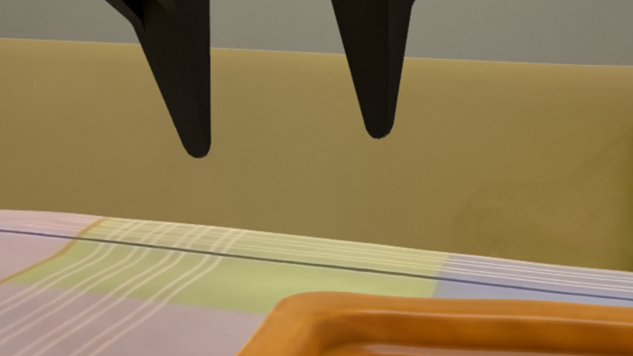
The distance from the camera to the spot at pixel (x=400, y=323) is 23 centimetres.
In camera coordinates, the spot at pixel (x=132, y=36) has a depth of 202 centimetres.
The range from the camera to the spot at pixel (x=476, y=52) is 187 centimetres.
The extra depth of the spot at pixel (x=588, y=31) over the spot at pixel (x=352, y=295) is 159 centimetres.
In this image, the depth of the spot at pixel (x=309, y=20) is roughly 193 centimetres.
The spot at pixel (x=172, y=306) has a depth from the camera of 43 centimetres.
